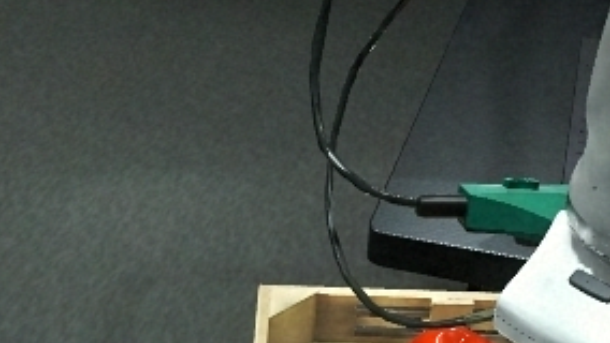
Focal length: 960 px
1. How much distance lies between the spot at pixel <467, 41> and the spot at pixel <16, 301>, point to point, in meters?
1.12 metres.
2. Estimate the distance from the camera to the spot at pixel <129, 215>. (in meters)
2.19 metres.
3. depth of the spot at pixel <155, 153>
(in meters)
2.43 metres.
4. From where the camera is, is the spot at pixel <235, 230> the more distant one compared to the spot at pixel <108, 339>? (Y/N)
Y.
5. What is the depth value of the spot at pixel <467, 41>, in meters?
1.24 metres.
